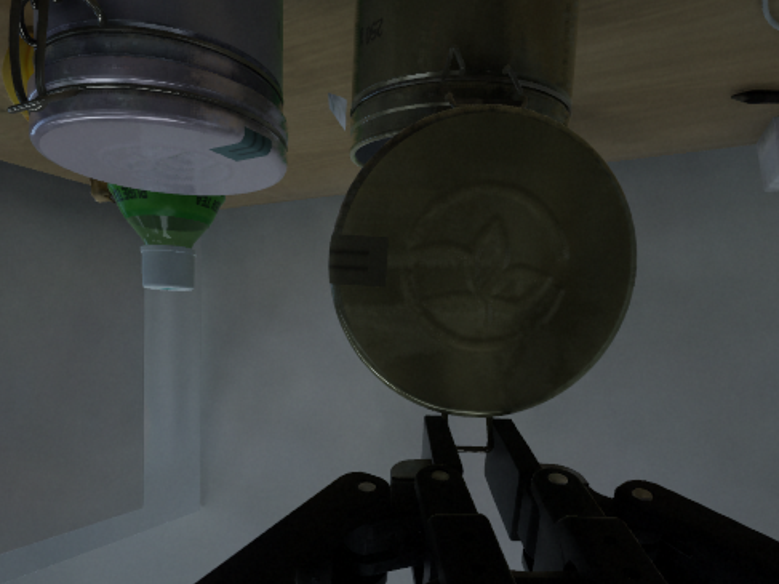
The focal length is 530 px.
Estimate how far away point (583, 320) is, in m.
0.157
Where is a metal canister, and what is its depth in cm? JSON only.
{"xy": [475, 242], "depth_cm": 15.3}
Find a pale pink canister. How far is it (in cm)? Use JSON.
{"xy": [195, 104], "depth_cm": 16.7}
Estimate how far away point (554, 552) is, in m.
0.111
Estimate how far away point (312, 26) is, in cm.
40.0
